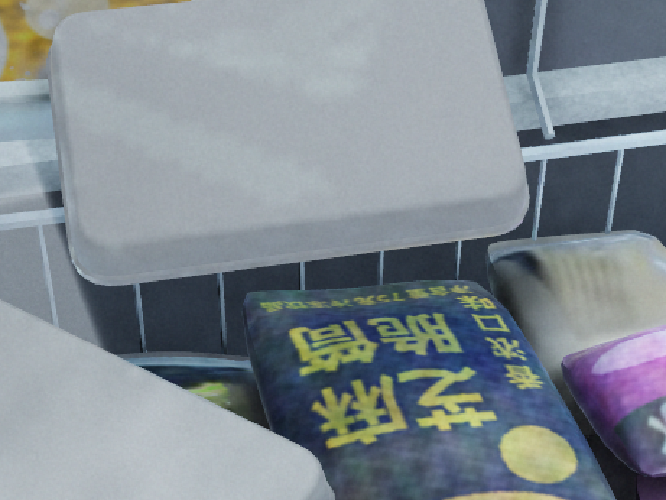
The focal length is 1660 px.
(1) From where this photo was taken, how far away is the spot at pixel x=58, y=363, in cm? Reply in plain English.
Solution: The depth is 31.4 cm.
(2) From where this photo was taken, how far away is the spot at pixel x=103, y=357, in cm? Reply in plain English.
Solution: The depth is 31.5 cm.
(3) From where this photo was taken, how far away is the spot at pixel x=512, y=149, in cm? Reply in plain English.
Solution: The depth is 35.0 cm.
